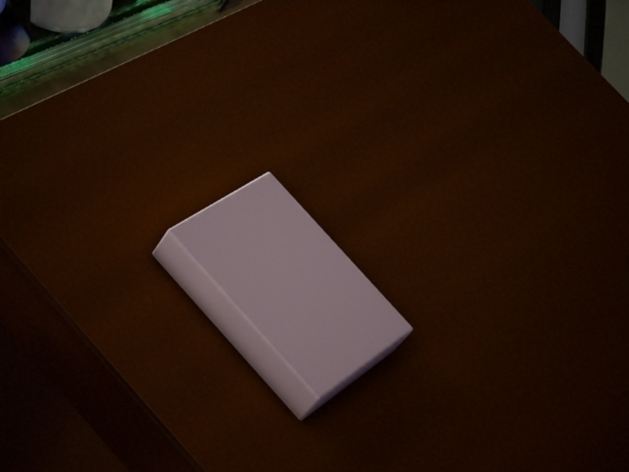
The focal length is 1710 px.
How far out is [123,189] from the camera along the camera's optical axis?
696 mm

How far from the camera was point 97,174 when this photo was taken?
2.279 feet

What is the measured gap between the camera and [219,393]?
0.657m

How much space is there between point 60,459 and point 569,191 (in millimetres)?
290

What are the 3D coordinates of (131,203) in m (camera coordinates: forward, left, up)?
(0.694, 0.074, 0.013)

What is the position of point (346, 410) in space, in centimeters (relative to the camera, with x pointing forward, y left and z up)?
(68.2, -1.3, -7.0)

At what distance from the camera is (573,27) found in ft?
4.004

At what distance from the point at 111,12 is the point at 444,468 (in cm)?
119.4

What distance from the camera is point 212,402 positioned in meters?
0.653

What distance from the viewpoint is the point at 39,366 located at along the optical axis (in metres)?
0.666

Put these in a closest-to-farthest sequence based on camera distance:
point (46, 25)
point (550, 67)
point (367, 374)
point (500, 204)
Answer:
point (367, 374)
point (500, 204)
point (550, 67)
point (46, 25)

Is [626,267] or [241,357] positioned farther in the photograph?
[626,267]

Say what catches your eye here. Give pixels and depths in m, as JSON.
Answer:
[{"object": "box", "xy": [233, 278], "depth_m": 0.671}]

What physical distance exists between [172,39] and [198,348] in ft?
4.103

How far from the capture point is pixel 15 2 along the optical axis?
38.61 inches

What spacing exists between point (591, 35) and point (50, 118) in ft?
1.998

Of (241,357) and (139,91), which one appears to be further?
(139,91)

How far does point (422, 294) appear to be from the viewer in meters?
0.741
